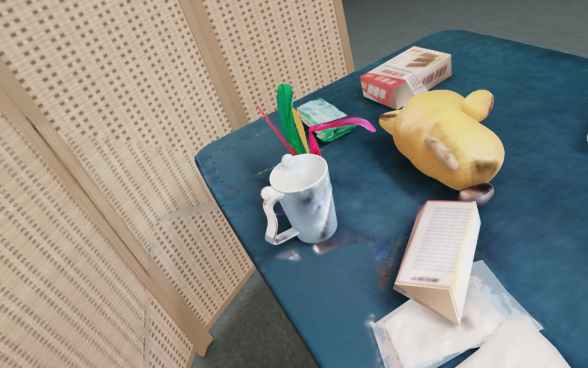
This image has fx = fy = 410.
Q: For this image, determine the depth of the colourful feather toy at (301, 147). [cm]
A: 65.2
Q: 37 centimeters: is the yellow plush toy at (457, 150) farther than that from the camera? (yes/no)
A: yes
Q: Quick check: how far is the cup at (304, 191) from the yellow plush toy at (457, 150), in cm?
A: 20.6
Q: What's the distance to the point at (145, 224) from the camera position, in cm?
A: 111.0
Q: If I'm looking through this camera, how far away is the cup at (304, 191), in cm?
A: 51.5
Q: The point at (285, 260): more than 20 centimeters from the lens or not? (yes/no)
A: yes
